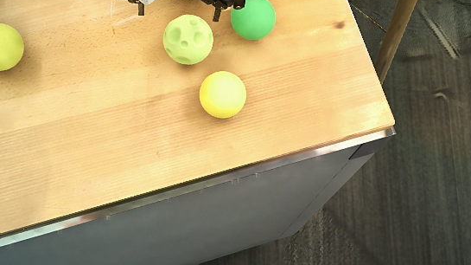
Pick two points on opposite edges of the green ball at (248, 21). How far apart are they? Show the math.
Real size ≈ 6.0 cm
Opposite edges: (237, 33), (269, 1)
Size in the image = √((269 - 237)² + (33 - 1)²) = 45 px
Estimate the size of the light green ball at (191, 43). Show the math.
Real size ≈ 6.4 cm
Opposite edges: (170, 21), (205, 57)
Size in the image = √((205 - 170)² + (57 - 21)²) = 50 px
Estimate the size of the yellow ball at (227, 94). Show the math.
Real size ≈ 5.9 cm
Opposite edges: (199, 94), (246, 94)
Size in the image = 246 - 199 = 47 px
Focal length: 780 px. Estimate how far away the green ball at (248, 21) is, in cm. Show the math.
Depth = focal length · real size / size in the image = 780 · 6.0 / 45 = 104.0 cm
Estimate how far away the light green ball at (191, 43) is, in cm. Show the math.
Depth = focal length · real size / size in the image = 780 · 6.4 / 50 = 99.8 cm
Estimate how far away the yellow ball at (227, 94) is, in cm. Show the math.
Depth = focal length · real size / size in the image = 780 · 5.9 / 47 = 97.9 cm
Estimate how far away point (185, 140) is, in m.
1.007
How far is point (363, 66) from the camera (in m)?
1.092
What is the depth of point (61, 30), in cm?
103.3
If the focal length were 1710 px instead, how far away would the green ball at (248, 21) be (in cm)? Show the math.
Depth = focal length · real size / size in the image = 1710 · 6.0 / 45 = 228.0 cm
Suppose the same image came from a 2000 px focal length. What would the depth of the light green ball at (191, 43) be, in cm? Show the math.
Depth = focal length · real size / size in the image = 2000 · 6.4 / 50 = 256.0 cm
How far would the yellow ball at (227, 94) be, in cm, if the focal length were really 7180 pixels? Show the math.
Depth = focal length · real size / size in the image = 7180 · 5.9 / 47 = 901.3 cm
